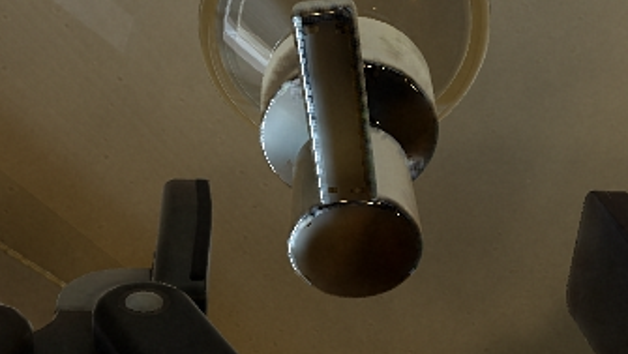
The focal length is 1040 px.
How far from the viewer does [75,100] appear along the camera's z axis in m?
0.390

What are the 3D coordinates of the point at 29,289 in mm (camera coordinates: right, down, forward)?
(-120, 48, 430)

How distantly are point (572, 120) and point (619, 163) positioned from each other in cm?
2.9

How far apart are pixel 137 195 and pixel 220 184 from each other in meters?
0.035

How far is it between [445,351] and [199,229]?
0.348 meters

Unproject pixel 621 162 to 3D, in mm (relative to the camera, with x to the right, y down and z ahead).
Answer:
(117, -6, 409)

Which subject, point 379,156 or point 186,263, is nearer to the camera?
point 186,263

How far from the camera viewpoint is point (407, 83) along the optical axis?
202 mm

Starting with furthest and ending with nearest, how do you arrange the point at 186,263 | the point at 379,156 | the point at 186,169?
the point at 186,169, the point at 379,156, the point at 186,263

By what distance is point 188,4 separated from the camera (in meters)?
0.366

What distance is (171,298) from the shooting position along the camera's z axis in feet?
0.392

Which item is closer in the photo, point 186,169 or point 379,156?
point 379,156

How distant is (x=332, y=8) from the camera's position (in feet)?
0.509

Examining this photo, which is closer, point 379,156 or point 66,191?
point 379,156

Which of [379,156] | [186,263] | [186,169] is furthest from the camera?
[186,169]

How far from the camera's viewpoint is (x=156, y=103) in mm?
391

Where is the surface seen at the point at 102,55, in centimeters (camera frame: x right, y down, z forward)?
(-7.8, -4.5, 37.8)

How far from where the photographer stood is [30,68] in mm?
381

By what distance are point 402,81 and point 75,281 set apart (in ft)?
0.296

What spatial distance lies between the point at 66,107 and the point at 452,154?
0.492 feet

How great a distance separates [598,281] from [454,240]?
0.896 feet

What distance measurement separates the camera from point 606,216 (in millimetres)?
159

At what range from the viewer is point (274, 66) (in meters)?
0.213
